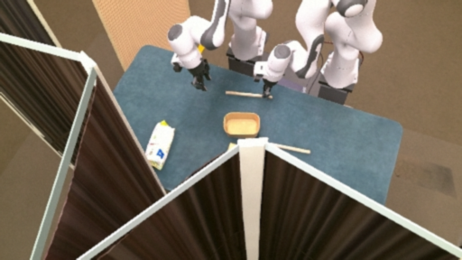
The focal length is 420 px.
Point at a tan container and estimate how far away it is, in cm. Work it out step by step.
Position in the image: (243, 125)
Opposite edges: (223, 125), (259, 125)
Size in pixels = 259 - 223 = 36 px
Physical size: about 17.0 cm
Distance from the camera = focal length * physical size / size in pixels = 420 * 17.0 / 36 = 198.3 cm
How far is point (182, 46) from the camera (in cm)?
162.0
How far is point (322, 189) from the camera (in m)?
0.905
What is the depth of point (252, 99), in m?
2.089
